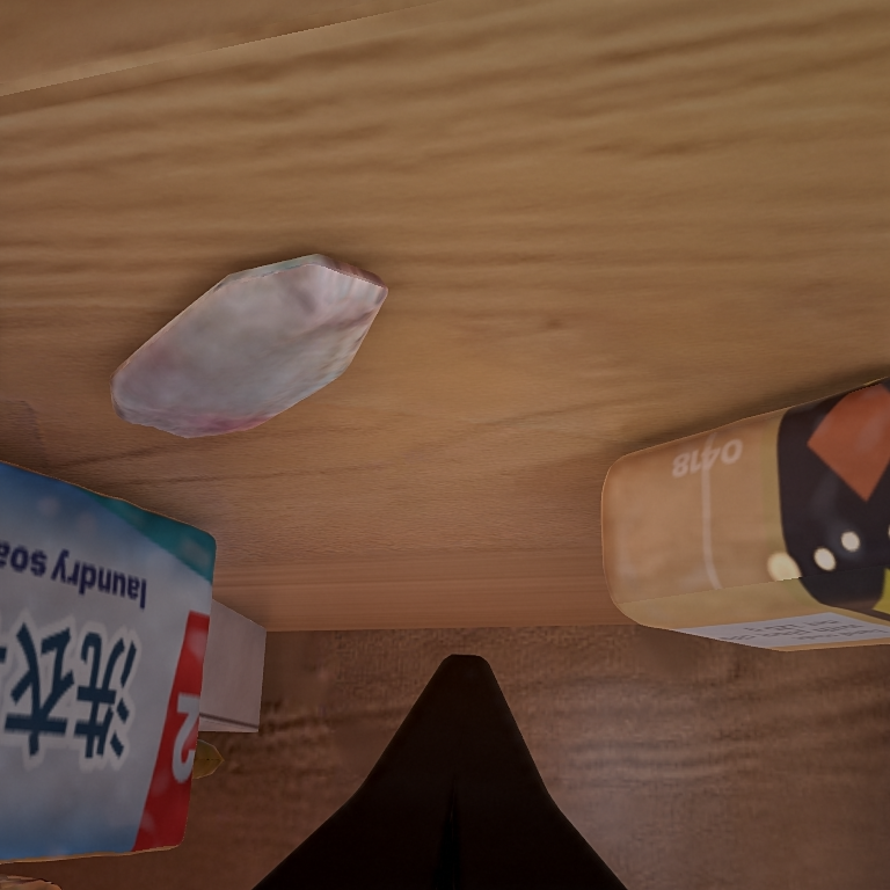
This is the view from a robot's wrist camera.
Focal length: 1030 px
Question: How close are the fingertips to the point at (139, 584), distance-wise?
Answer: 9.7 centimeters.

Question: How far ahead of the fingertips, along the gripper's axis, is the point at (225, 613)?
Answer: 15.7 centimeters.

Question: vertical gripper-frame offset to the point at (840, 471)?
Answer: Up: 1.8 centimeters.

Question: Right or left: which way to slide the gripper toward the point at (225, 613)?
Answer: Left.

